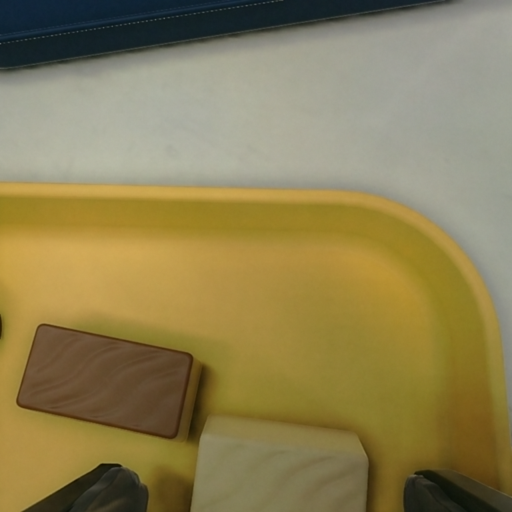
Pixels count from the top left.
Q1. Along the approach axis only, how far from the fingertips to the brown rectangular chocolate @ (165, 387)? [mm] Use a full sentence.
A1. The axial distance from the jaws to the brown rectangular chocolate @ (165, 387) is 12 mm.

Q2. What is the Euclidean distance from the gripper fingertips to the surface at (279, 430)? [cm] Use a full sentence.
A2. The surface at (279, 430) sits 1.4 cm from the gripper's fingertips.

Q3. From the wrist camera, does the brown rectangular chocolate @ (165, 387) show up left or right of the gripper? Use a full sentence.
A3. Relative to my fingers, the brown rectangular chocolate @ (165, 387) is on my left.

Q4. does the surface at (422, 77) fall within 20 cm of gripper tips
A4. yep

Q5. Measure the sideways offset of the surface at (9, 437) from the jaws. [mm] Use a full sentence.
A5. Measured left/right from the fingertips, the surface at (9, 437) sits 62 mm to the left.

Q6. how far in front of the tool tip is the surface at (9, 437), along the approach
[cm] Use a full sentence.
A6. The approach-axis offset between the TCP and the surface at (9, 437) is 1.6 cm.

